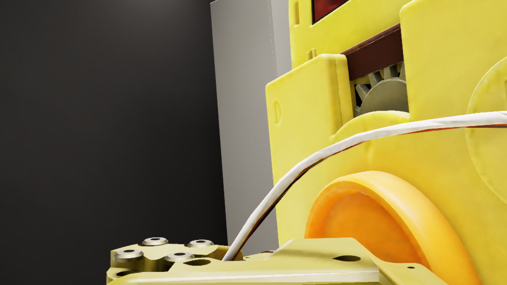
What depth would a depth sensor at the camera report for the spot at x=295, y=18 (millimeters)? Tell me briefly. Looks like 253 mm.
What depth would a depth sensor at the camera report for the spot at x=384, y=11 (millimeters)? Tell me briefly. Looks like 174 mm.
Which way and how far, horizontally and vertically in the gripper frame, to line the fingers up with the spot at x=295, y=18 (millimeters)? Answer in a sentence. Move 21 mm to the right and 119 mm up.
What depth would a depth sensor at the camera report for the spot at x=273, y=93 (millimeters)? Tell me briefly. Looks like 241 mm.
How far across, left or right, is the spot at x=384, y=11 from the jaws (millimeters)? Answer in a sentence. My estimate is 53 mm to the right.
